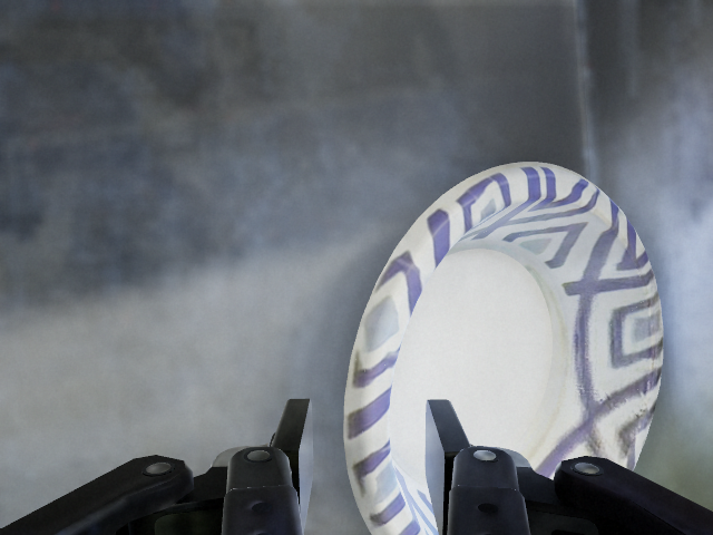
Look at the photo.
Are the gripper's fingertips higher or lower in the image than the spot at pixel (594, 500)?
higher
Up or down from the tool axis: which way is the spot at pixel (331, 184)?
up
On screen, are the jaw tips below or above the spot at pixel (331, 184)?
below
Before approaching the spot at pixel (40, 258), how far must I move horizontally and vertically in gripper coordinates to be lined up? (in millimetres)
left: 88, up: 47
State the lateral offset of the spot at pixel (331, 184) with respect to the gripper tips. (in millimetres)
left: 11
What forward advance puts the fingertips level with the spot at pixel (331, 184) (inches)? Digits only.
2.1
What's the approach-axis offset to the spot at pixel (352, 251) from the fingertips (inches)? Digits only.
2.3
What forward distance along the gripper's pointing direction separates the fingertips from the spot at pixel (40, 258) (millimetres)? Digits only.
5
